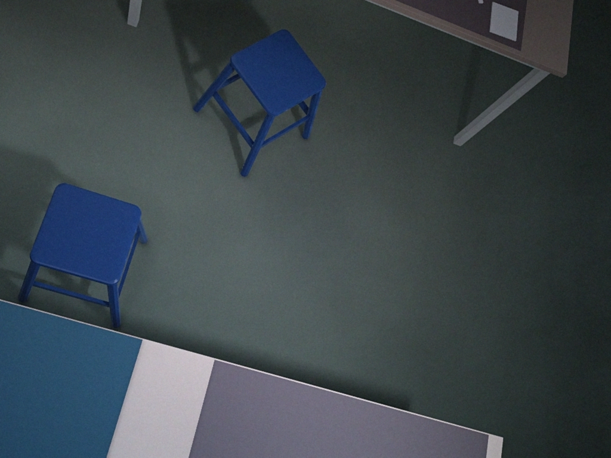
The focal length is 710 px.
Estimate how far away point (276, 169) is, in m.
2.993
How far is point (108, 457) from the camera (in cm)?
177.5
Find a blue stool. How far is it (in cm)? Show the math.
Pixel: (279, 59)
Edges: (233, 123), (314, 64)
Apparent size = √((314 - 233)² + (123 - 64)²) = 100 px
True size ≈ 39.5 cm
Distance = focal length · true size / apparent size = 710 · 39.5 / 100 = 280.4 cm
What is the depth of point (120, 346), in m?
1.860
